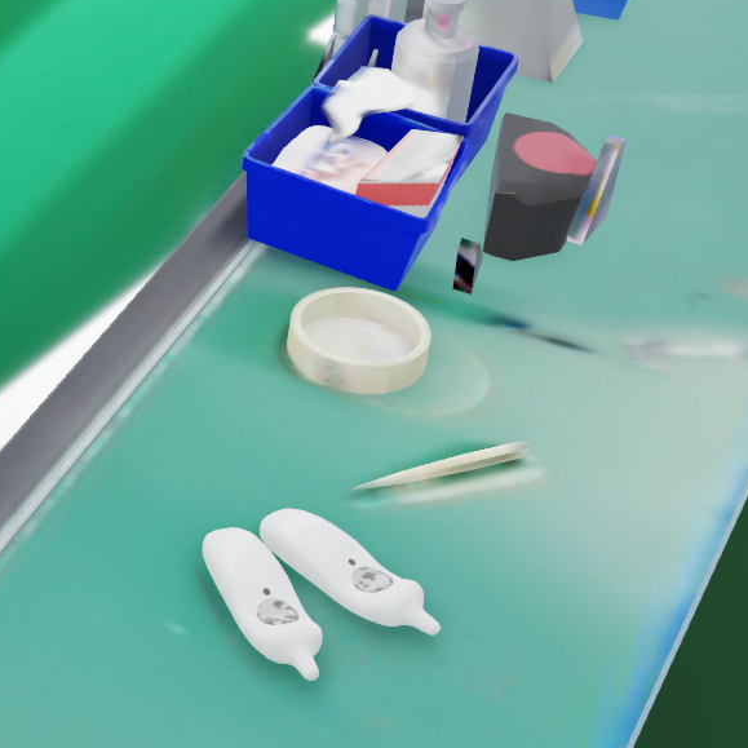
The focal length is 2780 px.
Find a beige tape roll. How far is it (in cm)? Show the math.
Position in the image: (395, 342)
Endpoints: (289, 330), (427, 351)
Apparent span = √((427 - 289)² + (351 - 330)²) = 140 px
Physical span ≈ 8.3 cm
Depth = focal length · physical span / apparent span = 2780 · 8.3 / 140 = 164.8 cm
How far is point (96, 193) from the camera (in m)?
1.81
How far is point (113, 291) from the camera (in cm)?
171.9
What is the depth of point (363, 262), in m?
1.73
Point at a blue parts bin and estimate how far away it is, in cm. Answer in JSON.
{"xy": [372, 253], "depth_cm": 172.0}
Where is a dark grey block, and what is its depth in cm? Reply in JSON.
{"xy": [541, 184], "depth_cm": 175.8}
